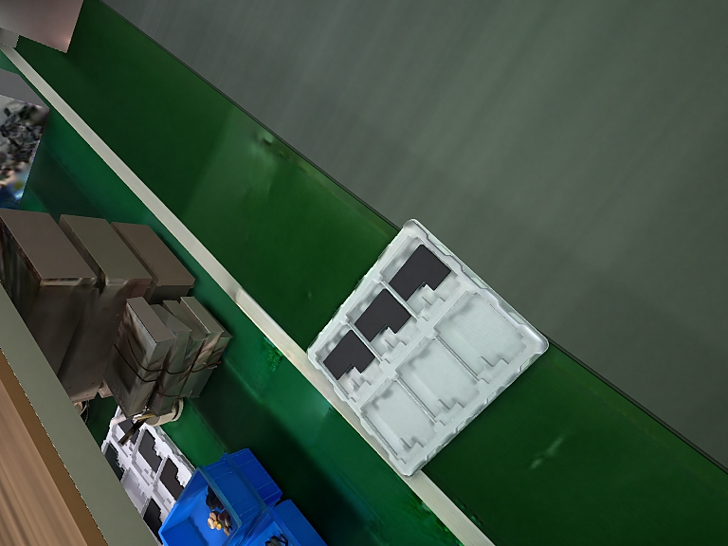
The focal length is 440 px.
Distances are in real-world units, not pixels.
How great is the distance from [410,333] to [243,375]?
1.319 feet

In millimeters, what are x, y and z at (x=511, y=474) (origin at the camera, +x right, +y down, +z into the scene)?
(215, 293, 644)

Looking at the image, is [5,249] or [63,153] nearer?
[5,249]

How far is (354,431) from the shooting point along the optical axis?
790 millimetres

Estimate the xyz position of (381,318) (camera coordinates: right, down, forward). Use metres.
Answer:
(0.029, 0.076, 0.742)

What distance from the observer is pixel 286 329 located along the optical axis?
85.8cm

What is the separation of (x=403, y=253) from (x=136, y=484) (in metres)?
0.922

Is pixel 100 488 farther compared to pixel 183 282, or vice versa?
pixel 183 282

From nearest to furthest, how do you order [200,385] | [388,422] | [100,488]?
1. [100,488]
2. [388,422]
3. [200,385]

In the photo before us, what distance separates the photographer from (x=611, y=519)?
0.580 meters

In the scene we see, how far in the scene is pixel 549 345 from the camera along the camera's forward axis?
24.31 inches

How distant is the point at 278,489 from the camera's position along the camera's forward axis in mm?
867

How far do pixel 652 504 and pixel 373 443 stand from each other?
0.401m

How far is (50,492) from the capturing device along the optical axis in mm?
456

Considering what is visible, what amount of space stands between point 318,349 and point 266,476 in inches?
11.61

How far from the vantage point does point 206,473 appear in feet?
2.628

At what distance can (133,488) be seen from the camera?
1106 mm
